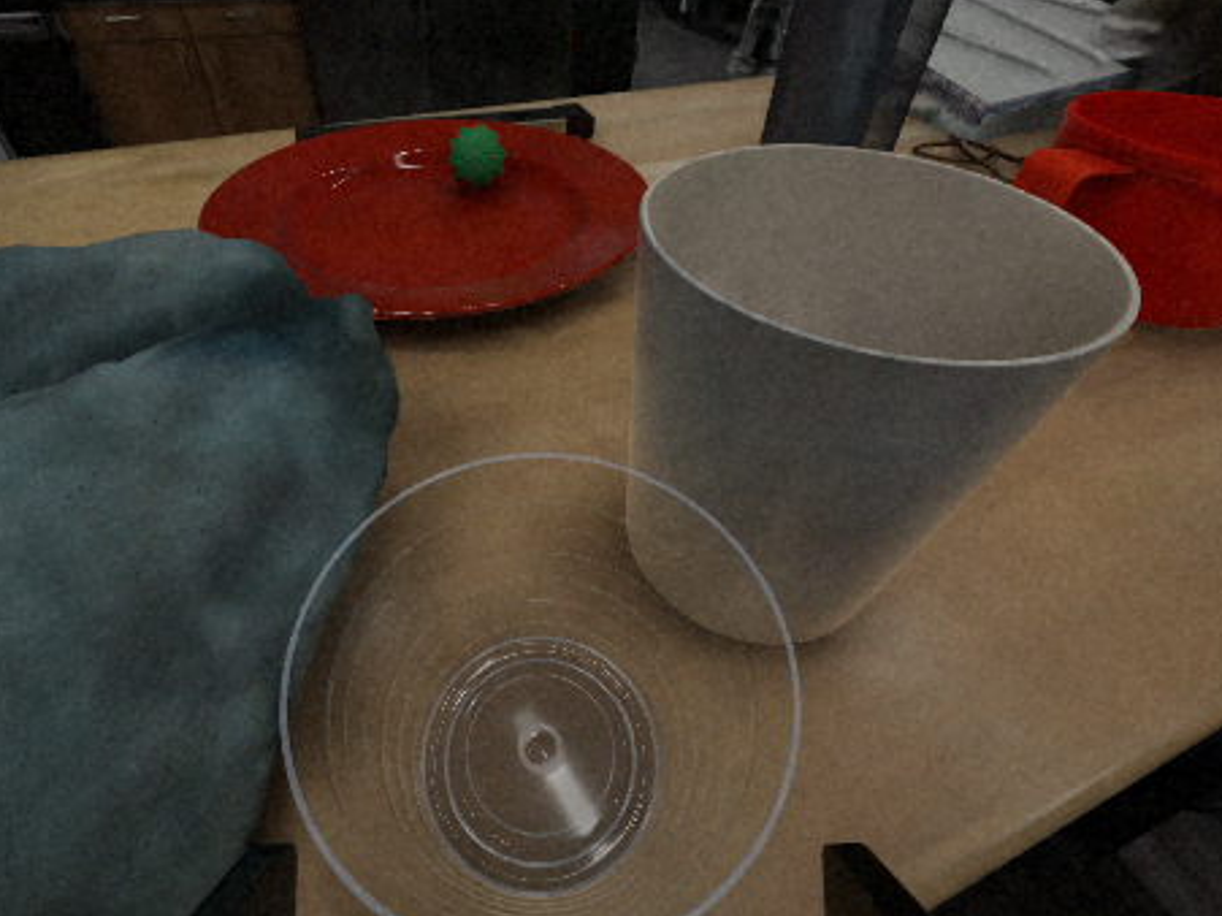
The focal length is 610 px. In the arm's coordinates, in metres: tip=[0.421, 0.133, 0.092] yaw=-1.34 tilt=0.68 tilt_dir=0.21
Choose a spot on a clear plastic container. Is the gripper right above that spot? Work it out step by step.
Clear plastic container: pixel (570, 741)
Where the gripper would land: (552, 894)
Error right in the picture: about 0.006 m
Error up in the picture: about 0.033 m
Picture right, in the arm's axes = (cos(yaw), sin(yaw)) = (cos(-1.34), sin(-1.34)) = (0.229, -0.973)
Picture up, in the arm's axes = (-sin(yaw), cos(yaw)) = (0.973, 0.229)
Move = error right * picture right + error up * picture up = 0.006 * (0.229, -0.973) + 0.033 * (0.973, 0.229) = (0.033, 0.002) m
New position = tip + move = (0.421, 0.133) + (0.033, 0.002) = (0.454, 0.135) m
Length of the move = sqrt(0.033^2 + 0.002^2) = 0.033 m
Lined up (within 0.02 m)? 0.033 >= 0.02, so no
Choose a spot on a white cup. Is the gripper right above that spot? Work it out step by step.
White cup: pixel (887, 299)
Where the gripper would land: (552, 894)
Error right in the picture: about 0.099 m
Error up in the picture: about 0.130 m
Picture right, in the arm's axes = (cos(yaw), sin(yaw)) = (cos(-1.34), sin(-1.34)) = (0.229, -0.973)
Picture up, in the arm's axes = (-sin(yaw), cos(yaw)) = (0.973, 0.229)
Move = error right * picture right + error up * picture up = 0.099 * (0.229, -0.973) + 0.130 * (0.973, 0.229) = (0.149, -0.067) m
New position = tip + move = (0.421, 0.133) + (0.149, -0.067) = (0.570, 0.066) m
Length of the move = sqrt(0.149^2 + (-0.067)^2) = 0.163 m
Lined up (within 0.02 m)? 0.163 >= 0.02, so no
